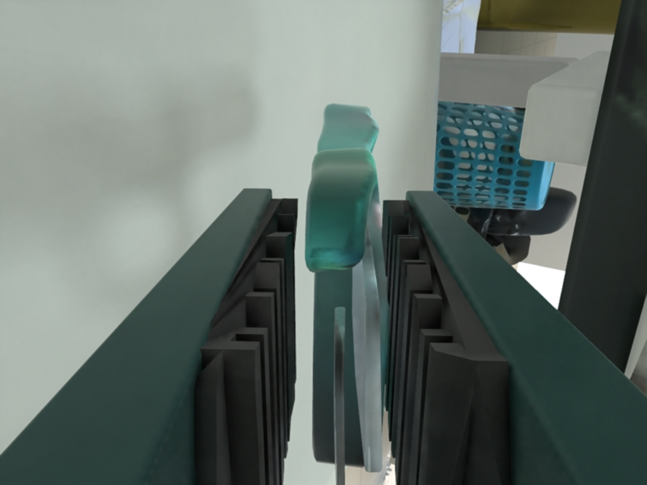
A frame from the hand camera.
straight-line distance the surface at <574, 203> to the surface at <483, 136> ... 0.517 m
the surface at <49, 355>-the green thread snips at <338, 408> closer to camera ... the green thread snips at <338, 408>
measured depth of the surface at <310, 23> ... 0.161 m
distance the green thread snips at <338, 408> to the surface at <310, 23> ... 0.139 m
